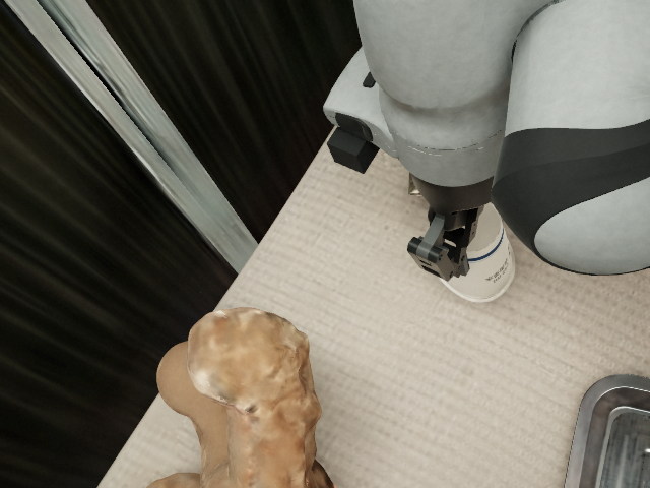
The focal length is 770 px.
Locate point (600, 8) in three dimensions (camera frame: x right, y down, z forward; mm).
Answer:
(125, -107, 350)

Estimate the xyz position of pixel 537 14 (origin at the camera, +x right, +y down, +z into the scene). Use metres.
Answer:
(0.104, -0.112, 0.377)

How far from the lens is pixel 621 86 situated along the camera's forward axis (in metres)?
0.33

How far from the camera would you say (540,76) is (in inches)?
13.97

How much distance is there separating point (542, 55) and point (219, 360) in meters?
0.31

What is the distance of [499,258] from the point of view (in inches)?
25.76

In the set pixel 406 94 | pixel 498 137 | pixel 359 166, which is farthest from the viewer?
pixel 359 166

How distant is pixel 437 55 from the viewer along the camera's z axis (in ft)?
1.24

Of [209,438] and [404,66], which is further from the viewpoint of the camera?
[209,438]

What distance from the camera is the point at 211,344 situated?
1.789 feet

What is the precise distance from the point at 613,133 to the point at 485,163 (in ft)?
0.52

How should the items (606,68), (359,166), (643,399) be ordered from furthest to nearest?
1. (643,399)
2. (359,166)
3. (606,68)

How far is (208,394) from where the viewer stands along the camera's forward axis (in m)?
0.55

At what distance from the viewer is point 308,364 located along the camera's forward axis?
586 mm

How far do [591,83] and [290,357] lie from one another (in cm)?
30.4

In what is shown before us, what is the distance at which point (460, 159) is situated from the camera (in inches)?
18.16

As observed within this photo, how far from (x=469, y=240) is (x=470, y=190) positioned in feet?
0.27

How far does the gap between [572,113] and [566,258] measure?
0.07m

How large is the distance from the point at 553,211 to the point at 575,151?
0.095ft

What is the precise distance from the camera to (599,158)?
313mm

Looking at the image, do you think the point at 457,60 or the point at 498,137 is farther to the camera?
the point at 498,137

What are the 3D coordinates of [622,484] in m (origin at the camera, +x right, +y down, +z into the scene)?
(0.234, 0.189, 0.605)

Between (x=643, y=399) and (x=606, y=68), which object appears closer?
(x=606, y=68)
